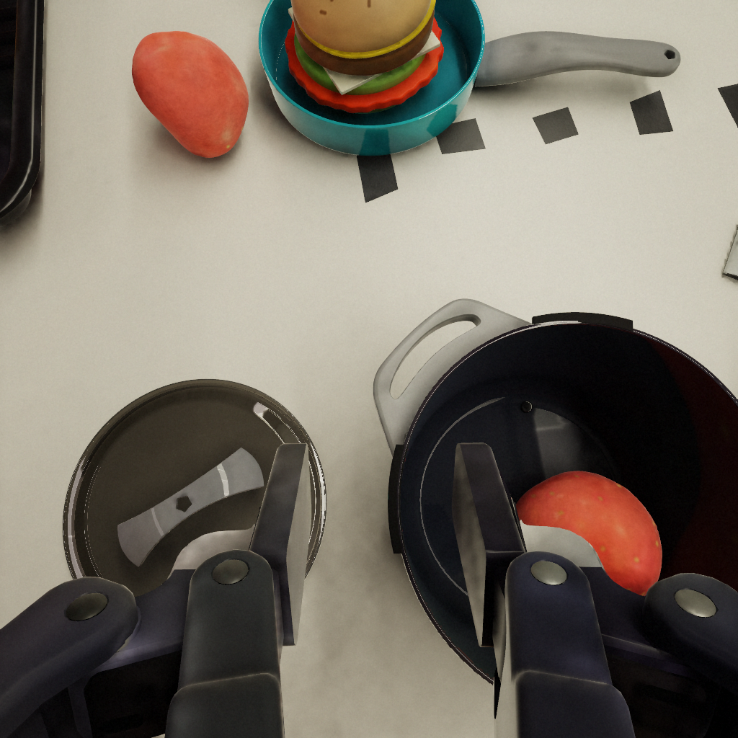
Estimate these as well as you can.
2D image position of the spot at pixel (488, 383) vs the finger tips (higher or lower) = higher
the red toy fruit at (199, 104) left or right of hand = left
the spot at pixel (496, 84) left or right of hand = right
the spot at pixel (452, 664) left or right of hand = right
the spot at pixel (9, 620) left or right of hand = left
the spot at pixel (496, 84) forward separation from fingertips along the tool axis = 22.5 cm
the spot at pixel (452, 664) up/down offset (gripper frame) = down by 12.7 cm
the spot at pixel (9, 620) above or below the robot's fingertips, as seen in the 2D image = below
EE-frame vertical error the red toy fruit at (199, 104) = up by 8.2 cm
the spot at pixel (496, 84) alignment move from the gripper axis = right by 6.3 cm, up by 9.3 cm
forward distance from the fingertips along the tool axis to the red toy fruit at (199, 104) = 18.3 cm
